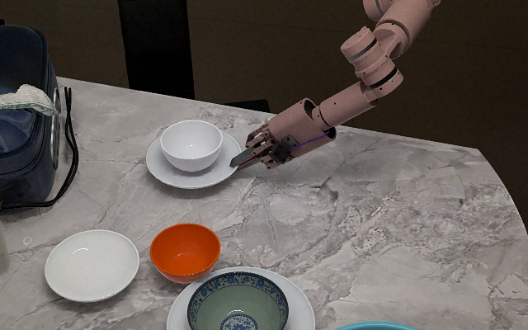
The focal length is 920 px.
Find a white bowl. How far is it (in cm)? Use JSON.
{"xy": [195, 136], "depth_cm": 172.5}
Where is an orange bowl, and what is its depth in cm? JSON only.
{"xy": [181, 248], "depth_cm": 155.1}
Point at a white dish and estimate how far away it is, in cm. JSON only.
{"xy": [90, 278], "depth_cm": 151.5}
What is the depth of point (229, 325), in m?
1.433
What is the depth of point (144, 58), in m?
1.945
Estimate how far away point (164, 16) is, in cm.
188.3
